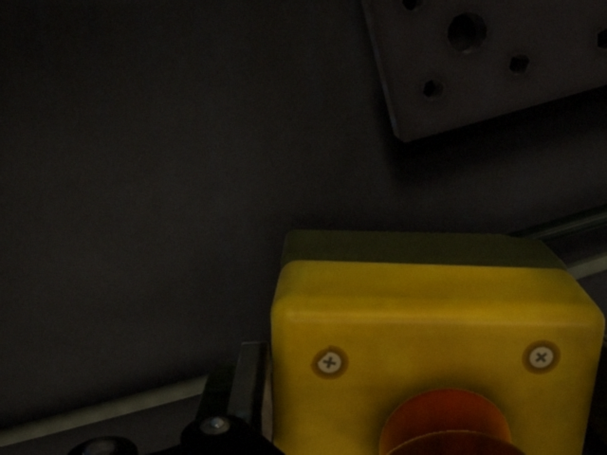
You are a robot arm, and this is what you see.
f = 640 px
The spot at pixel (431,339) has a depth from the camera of 137 millimeters.
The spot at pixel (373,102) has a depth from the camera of 194 millimeters.
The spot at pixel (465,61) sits 181 millimeters from the camera.
